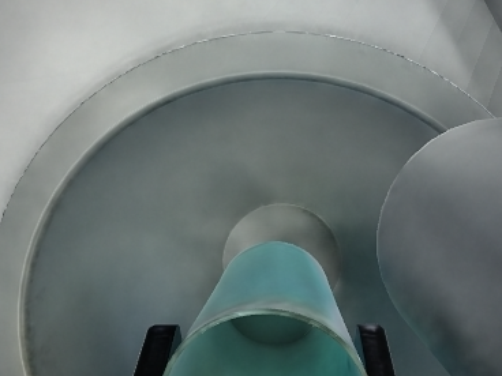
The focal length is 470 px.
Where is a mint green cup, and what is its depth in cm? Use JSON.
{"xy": [276, 369], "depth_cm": 15.4}
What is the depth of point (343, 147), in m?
0.168
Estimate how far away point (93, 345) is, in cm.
16.0
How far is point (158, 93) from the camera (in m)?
0.123
